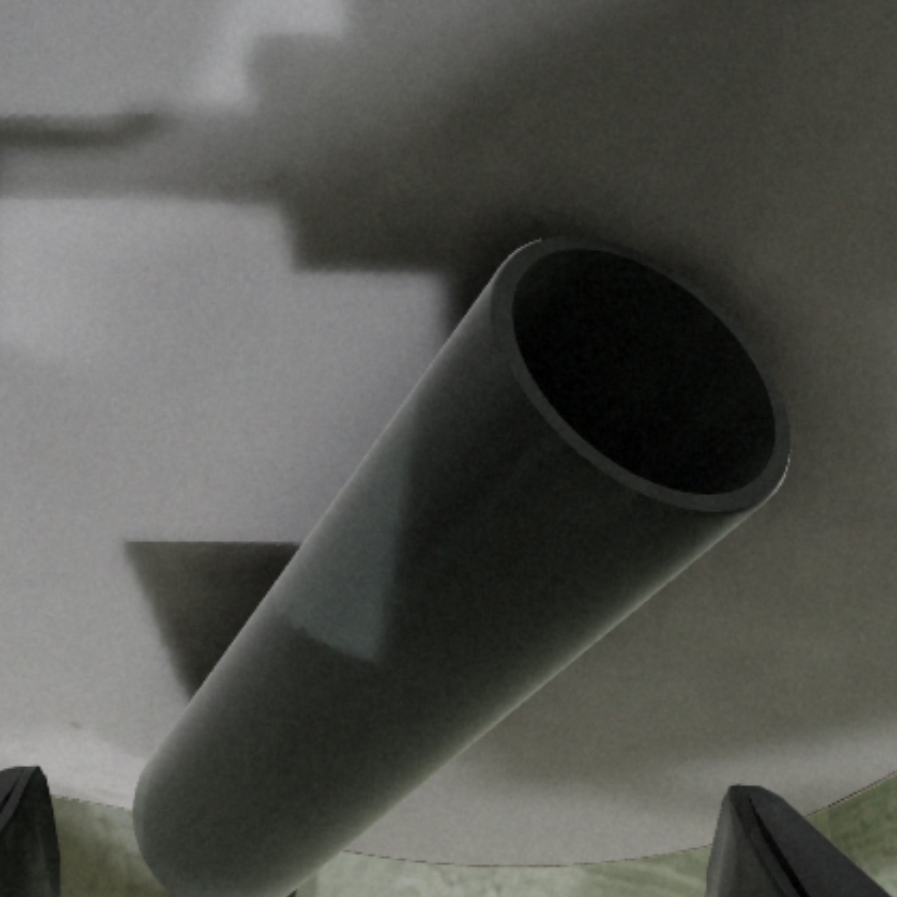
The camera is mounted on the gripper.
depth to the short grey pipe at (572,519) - 0.082 m
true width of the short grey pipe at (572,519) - 0.025 m
